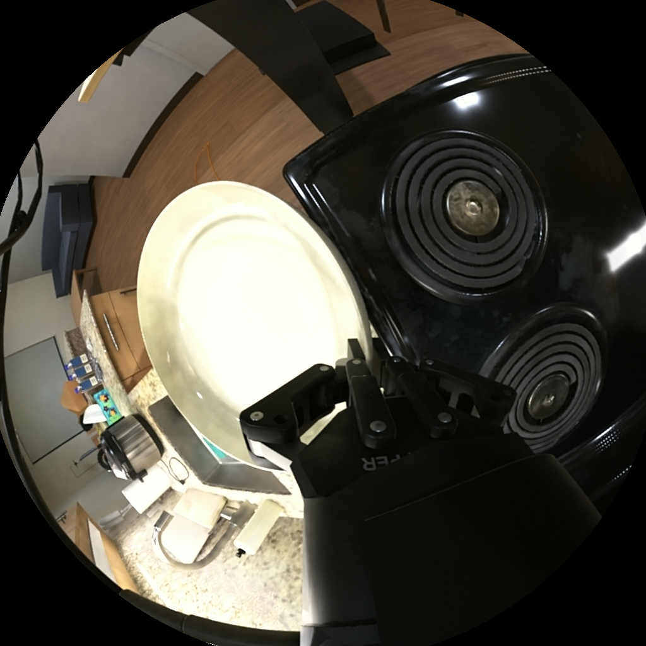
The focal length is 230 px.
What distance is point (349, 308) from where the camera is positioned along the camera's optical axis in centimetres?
17.8

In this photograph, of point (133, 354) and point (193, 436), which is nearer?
point (193, 436)

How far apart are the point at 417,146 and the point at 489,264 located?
14.1 cm

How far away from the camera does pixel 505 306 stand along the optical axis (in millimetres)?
187

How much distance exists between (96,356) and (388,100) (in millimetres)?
1495

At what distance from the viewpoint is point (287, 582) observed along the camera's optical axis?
305mm

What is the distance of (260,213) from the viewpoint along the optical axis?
0.181m

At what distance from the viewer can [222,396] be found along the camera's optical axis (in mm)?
280

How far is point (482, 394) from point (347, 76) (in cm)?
158.8

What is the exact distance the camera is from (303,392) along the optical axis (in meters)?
0.102

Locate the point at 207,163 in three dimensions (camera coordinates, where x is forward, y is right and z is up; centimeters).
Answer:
(122.0, -79.4, 109.9)

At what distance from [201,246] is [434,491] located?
26.8cm

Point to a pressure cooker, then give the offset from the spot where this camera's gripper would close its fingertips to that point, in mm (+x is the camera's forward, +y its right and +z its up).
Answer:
(136, 436), offset (458, -755, -422)

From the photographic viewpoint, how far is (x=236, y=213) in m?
0.191

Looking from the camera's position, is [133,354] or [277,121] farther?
[277,121]

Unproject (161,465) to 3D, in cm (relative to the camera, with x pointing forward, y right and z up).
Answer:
(88.6, -87.3, -77.1)

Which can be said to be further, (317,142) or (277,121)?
(277,121)

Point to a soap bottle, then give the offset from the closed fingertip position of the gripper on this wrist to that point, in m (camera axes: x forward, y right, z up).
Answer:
[256, 537], offset (0.241, -0.204, -0.540)

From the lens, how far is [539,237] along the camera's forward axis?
15.1 centimetres
